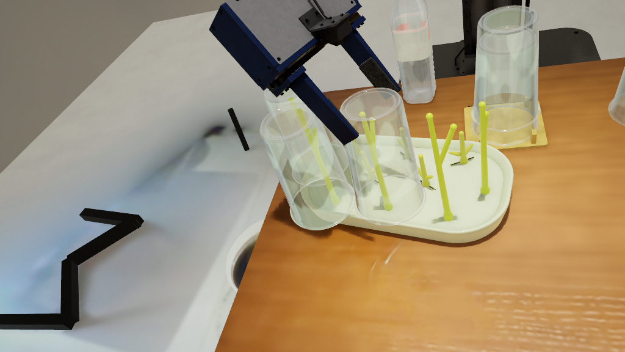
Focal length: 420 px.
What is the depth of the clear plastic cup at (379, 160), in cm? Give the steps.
Real span ≈ 17.1 cm
Edges: (362, 89), (396, 224)
Apparent span = √((396 − 362)² + (224 − 89)²) = 139 px
Depth = focal length × real span ÷ apparent span = 420 × 17.1 ÷ 139 = 51.7 cm
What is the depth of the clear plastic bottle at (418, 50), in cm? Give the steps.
Real span ≈ 6.0 cm
Edges: (395, 53), (432, 49)
Apparent span = √((432 − 395)² + (53 − 49)²) = 37 px
Depth = focal length × real span ÷ apparent span = 420 × 6.0 ÷ 37 = 68.1 cm
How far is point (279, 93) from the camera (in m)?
0.434
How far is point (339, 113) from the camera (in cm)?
43.8
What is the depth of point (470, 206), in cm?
54.2
